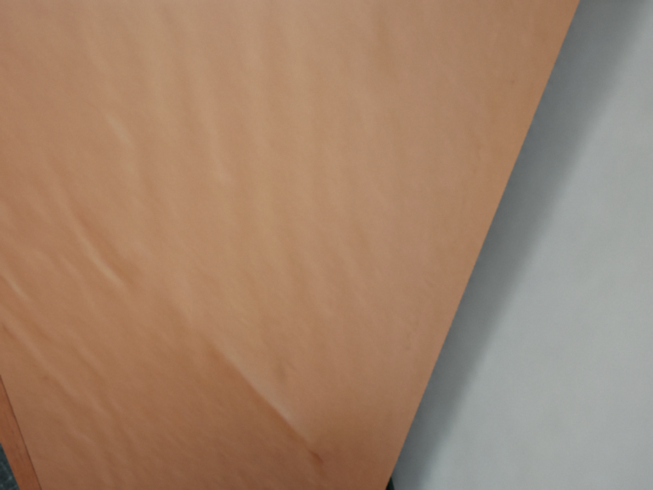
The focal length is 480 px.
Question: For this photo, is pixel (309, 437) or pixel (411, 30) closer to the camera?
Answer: Pixel (411, 30)

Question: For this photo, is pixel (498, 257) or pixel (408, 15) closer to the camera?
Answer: Pixel (408, 15)

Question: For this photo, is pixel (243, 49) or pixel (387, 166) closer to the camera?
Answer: Pixel (243, 49)

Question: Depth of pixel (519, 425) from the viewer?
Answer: Roughly 393 millimeters

